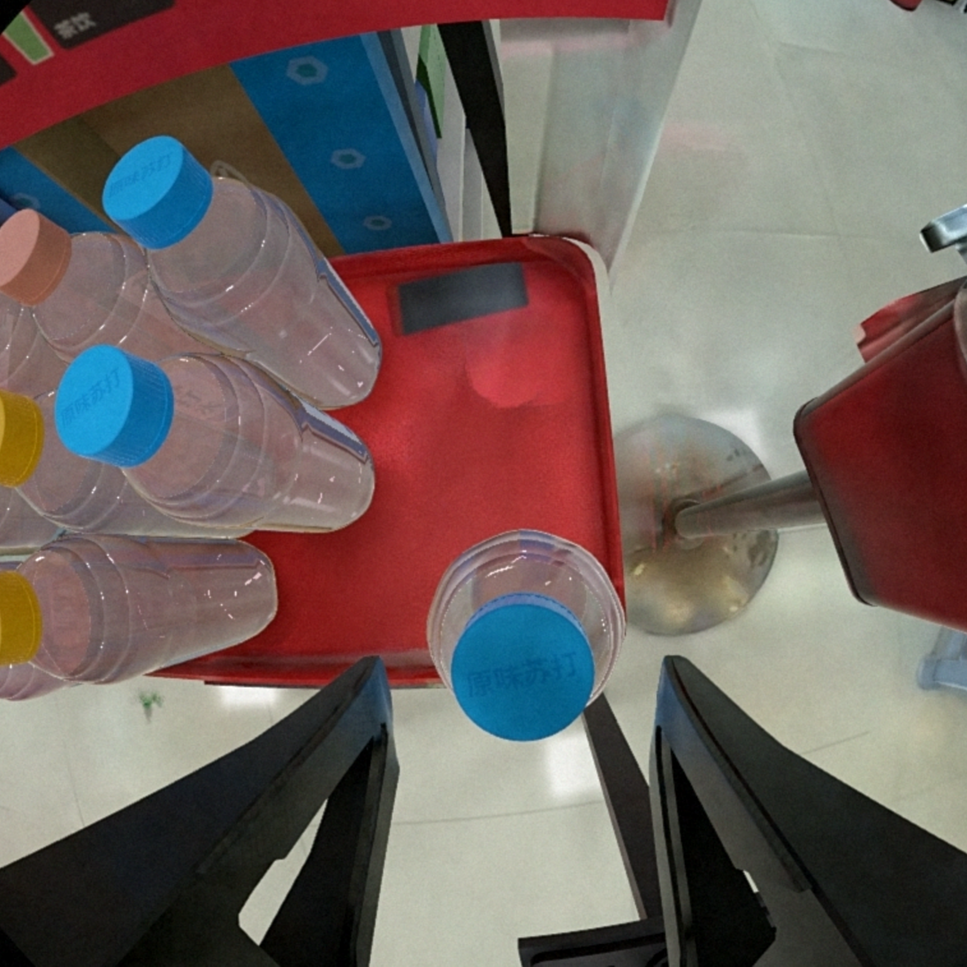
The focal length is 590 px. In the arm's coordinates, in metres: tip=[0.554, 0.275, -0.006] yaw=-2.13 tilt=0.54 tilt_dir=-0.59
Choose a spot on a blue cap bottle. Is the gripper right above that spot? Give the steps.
Blue cap bottle: pixel (226, 436)
Spot straight below the gripper: (520, 669)
Offset right in the picture ≈ -0.089 m
Offset up in the picture ≈ 0.057 m
Picture right, in the arm's axes = (cos(yaw), sin(yaw)) = (cos(-2.13), sin(-2.13)) = (-0.531, -0.848)
Picture up, in the arm's axes = (-sin(yaw), cos(yaw)) = (0.848, -0.531)
Move = offset right × picture right + offset up × picture up = -0.089 × (-0.531, -0.848) + 0.057 × (0.848, -0.531) = (0.096, 0.045) m
New position = tip + move = (0.554, 0.275) + (0.096, 0.045) = (0.650, 0.320) m
Length of the move = √(0.096² + 0.045²) = 0.106 m
Lined up (within 0.02 m)? 0.106 ≥ 0.02, so no
